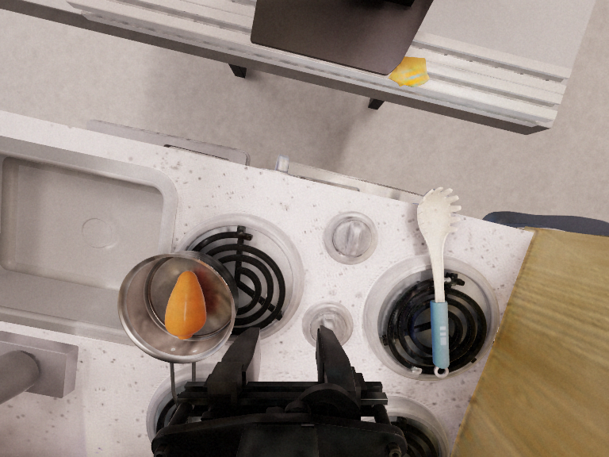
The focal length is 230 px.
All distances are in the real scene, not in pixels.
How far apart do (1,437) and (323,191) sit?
0.45 metres

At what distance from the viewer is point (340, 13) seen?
0.574ft

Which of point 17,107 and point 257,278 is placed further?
point 17,107

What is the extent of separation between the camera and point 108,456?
263 mm

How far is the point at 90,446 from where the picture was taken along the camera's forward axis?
0.26 metres

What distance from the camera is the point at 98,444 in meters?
0.26

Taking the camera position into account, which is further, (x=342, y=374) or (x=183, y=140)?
(x=183, y=140)

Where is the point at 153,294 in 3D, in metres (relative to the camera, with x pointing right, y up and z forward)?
(-0.143, -0.062, 0.216)

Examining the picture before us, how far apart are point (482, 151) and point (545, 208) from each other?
12.68 inches

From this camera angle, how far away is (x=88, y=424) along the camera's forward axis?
258 mm

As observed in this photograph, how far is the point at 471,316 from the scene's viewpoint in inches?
8.72

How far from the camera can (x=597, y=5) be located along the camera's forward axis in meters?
0.74

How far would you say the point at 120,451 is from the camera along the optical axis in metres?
0.26

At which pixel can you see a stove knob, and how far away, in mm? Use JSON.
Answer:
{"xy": [354, 235], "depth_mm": 207}

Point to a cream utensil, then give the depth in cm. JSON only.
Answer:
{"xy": [437, 229], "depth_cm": 22.0}

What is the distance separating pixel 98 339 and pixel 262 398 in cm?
24.5

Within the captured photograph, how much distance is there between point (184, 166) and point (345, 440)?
233 millimetres

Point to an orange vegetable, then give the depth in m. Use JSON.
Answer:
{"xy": [180, 320], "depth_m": 0.184}

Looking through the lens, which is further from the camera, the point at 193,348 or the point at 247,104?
the point at 247,104

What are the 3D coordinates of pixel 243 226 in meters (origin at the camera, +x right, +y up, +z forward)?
(-0.056, 0.002, 0.212)
